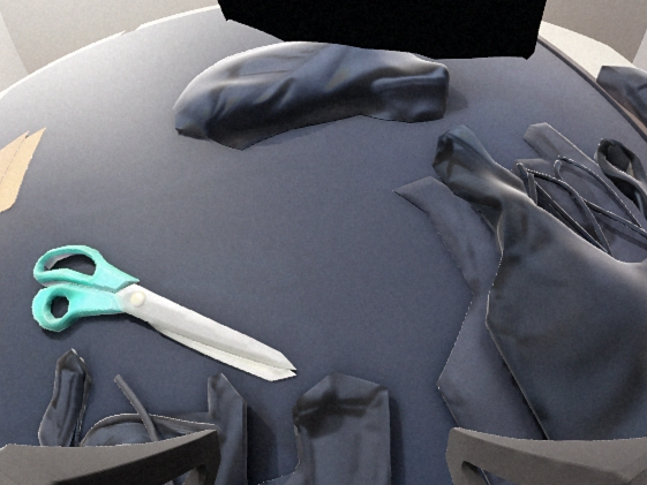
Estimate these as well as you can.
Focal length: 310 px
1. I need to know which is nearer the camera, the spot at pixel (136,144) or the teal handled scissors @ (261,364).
The teal handled scissors @ (261,364)
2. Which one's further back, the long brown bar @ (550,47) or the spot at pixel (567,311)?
The long brown bar @ (550,47)
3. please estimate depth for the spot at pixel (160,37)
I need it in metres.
0.501 metres
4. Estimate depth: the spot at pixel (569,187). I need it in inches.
8.4 inches
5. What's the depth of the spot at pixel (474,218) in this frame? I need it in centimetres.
20.8 centimetres
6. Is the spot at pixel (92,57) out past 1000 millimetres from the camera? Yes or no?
No
